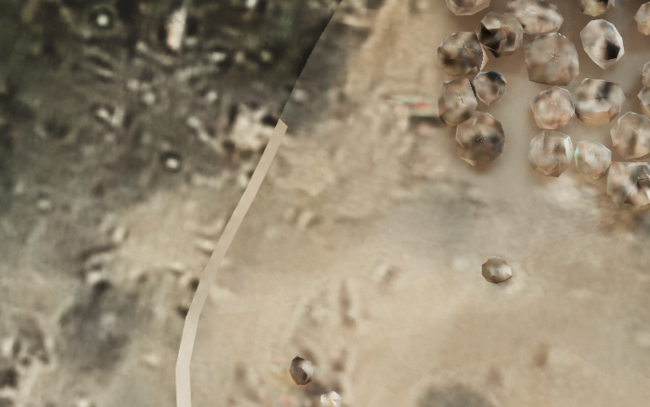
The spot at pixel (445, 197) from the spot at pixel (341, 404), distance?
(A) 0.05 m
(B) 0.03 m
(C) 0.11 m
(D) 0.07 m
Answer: A
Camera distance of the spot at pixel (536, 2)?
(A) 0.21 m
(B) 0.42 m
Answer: B
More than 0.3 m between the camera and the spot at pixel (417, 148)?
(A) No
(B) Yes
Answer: B
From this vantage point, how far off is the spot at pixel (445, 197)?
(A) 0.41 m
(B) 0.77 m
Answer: A
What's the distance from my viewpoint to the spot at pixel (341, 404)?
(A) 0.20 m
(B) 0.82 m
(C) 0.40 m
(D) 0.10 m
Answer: C
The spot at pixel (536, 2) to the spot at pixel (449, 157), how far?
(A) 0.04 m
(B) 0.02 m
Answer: A
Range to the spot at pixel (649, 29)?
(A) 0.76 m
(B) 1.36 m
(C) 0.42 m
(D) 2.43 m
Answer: C
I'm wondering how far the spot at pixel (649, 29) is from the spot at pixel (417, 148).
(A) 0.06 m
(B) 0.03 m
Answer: A
